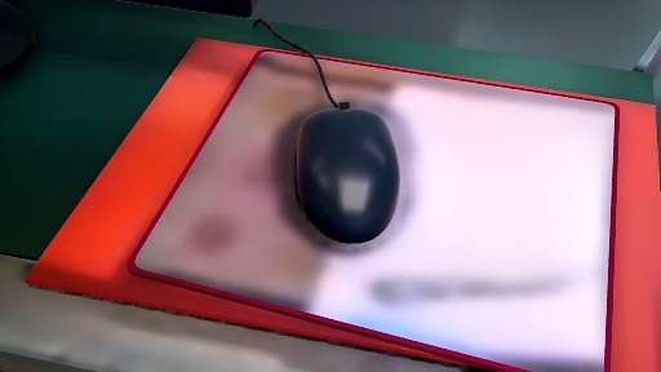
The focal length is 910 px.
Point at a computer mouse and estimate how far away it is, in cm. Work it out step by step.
Location: (328, 181)
Edges: (296, 173), (399, 173)
Size in pixels = 399 − 296 = 103 px
Actual size ≈ 6.0 cm
Depth = focal length × actual size / size in pixels = 910 × 6.0 / 103 = 53.0 cm
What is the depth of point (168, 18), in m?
0.72
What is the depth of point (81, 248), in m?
0.51
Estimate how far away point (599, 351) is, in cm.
45.7
